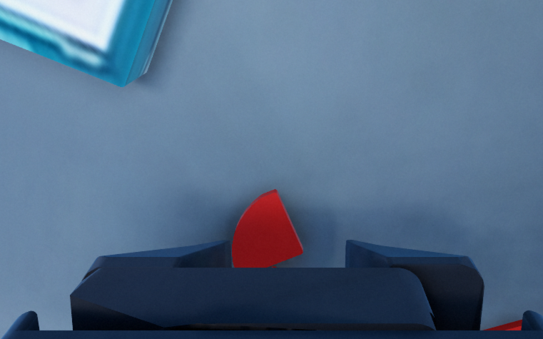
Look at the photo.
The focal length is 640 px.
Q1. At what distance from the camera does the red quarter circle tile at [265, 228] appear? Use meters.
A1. 0.224 m

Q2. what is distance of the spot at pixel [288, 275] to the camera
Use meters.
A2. 0.130 m

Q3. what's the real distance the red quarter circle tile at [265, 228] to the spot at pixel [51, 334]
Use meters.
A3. 0.118 m

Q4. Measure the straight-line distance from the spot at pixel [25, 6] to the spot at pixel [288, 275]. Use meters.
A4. 0.110 m

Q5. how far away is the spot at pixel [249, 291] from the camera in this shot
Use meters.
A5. 0.126 m

